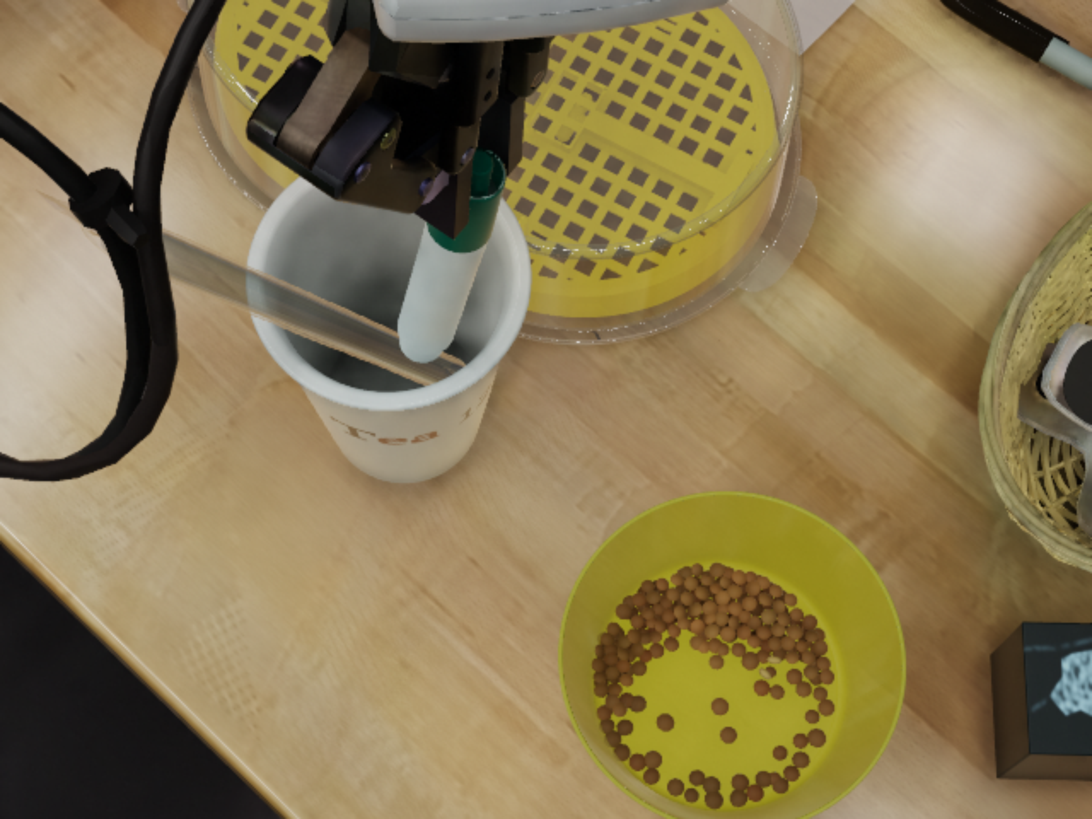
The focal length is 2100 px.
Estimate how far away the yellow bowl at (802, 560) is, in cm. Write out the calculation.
Actual span ≈ 12.1 cm
Edge pixels: (558, 655), (906, 655)
Span in pixels = 906 − 558 = 348 px
Depth = focal length × actual span ÷ span in pixels = 2100 × 12.1 ÷ 348 = 73.0 cm
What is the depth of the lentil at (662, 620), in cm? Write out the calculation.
Actual span ≈ 2.3 cm
Edge pixels: (636, 590), (677, 637)
Span in pixels = √((677 − 636)² + (637 − 590)²) = 62 px
Depth = focal length × actual span ÷ span in pixels = 2100 × 2.3 ÷ 62 = 77.9 cm
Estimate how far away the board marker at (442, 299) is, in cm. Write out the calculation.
Actual span ≈ 1.7 cm
Edge pixels: (408, 289), (463, 306)
Span in pixels = √((463 − 408)² + (306 − 289)²) = 58 px
Depth = focal length × actual span ÷ span in pixels = 2100 × 1.7 ÷ 58 = 61.6 cm
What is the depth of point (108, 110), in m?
0.838
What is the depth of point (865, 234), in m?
0.827
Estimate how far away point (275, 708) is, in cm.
75.9
